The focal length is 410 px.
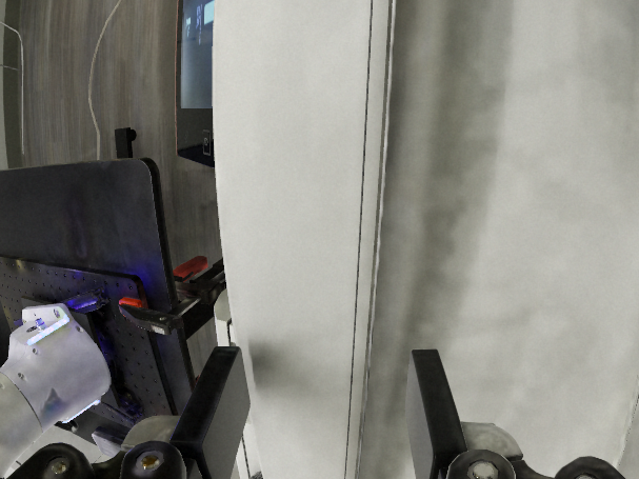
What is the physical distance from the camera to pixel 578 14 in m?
0.100

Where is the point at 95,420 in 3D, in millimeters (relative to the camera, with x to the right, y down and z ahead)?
(-464, 360, 704)

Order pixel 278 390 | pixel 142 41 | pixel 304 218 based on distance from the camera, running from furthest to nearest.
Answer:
pixel 142 41
pixel 278 390
pixel 304 218

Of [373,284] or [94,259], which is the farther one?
[94,259]

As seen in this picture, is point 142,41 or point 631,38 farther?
point 142,41

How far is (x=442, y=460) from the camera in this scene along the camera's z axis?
6.7cm

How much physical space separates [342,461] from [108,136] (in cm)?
181.4

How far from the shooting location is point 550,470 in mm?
141

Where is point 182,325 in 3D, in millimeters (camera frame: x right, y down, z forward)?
(-169, 104, 483)

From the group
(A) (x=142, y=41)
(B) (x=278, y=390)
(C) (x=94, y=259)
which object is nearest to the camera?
(B) (x=278, y=390)

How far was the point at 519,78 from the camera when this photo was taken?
4.28 inches

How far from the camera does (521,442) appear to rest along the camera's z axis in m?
0.143

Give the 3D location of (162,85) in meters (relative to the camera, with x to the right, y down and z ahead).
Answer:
(-0.606, -0.591, 1.443)

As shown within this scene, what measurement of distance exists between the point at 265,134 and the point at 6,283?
2.703ft

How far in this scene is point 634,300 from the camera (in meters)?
0.120

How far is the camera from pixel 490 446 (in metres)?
0.069

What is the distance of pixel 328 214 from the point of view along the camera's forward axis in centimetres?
9.5

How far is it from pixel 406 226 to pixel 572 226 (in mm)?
58

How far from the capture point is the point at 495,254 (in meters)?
0.124

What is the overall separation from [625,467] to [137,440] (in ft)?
0.607

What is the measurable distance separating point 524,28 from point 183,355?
547mm

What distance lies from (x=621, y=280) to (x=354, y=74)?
11.9cm

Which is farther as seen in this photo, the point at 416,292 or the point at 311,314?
the point at 416,292
